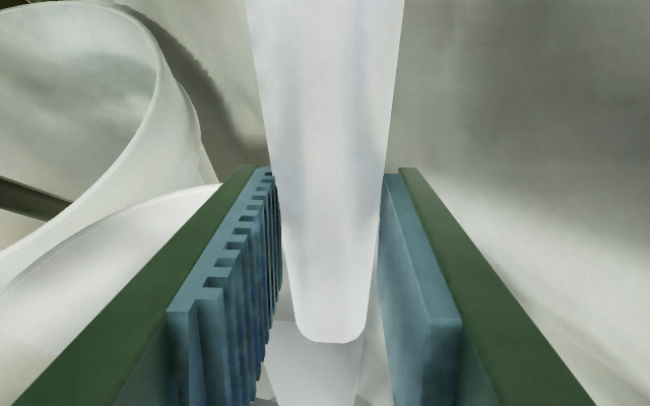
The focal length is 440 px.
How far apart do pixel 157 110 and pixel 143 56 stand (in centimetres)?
7.6

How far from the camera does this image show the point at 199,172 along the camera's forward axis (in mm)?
228

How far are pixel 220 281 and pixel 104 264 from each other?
0.464 ft

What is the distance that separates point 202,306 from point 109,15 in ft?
0.780

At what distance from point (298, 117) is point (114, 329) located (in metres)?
0.037

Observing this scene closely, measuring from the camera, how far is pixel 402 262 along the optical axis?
0.054m

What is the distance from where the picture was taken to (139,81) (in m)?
0.265

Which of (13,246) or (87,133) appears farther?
(87,133)

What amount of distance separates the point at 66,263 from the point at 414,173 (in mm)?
133

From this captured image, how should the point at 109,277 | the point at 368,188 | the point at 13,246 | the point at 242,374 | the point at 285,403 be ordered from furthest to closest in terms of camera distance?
the point at 285,403 > the point at 109,277 > the point at 13,246 > the point at 368,188 > the point at 242,374

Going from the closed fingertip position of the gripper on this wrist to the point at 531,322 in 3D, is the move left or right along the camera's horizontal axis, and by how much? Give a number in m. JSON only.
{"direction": "right", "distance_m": 0.017}

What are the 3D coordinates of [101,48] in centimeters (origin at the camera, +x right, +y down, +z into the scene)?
(-12.8, -8.8, 25.3)

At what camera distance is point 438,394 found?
0.041 m

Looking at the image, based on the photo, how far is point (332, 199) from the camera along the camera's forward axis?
0.246 feet

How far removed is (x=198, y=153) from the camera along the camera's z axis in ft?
0.709

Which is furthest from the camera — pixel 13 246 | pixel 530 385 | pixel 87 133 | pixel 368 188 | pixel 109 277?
pixel 87 133

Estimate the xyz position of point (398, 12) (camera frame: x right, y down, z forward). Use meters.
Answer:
(0.009, -0.023, 0.053)

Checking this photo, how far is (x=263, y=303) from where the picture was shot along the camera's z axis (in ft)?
0.224

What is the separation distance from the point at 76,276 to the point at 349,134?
139 millimetres

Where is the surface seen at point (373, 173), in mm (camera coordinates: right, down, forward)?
(8, -5, 72)

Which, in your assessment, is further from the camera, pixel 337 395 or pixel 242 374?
pixel 337 395

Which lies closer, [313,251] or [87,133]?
[313,251]

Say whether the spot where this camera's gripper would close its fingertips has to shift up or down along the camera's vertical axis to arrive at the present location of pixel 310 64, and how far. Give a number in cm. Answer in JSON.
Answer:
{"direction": "up", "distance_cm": 2.2}

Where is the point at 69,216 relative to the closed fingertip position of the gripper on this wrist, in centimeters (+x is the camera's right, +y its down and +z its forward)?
(-8.9, 0.0, 6.9)

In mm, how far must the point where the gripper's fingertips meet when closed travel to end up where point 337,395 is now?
120

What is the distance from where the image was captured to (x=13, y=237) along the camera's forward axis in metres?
0.302

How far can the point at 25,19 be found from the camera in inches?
9.50
